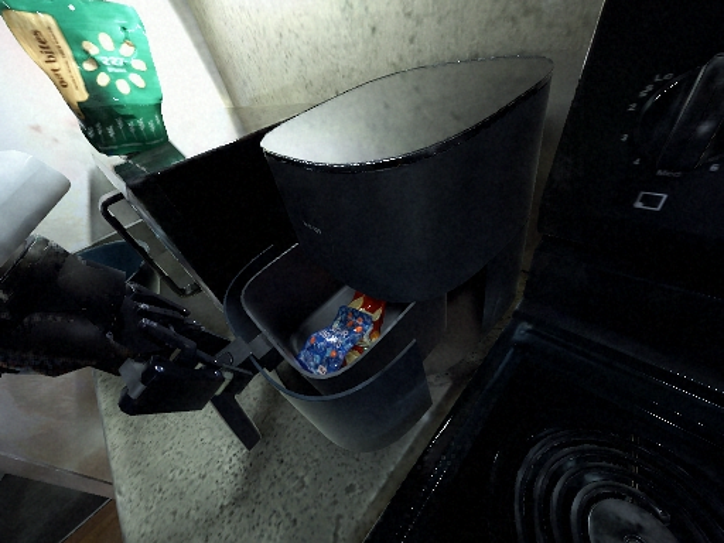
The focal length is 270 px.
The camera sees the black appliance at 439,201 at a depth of eight inches.
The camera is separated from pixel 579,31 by ten inches.
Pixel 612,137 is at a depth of eight inches.
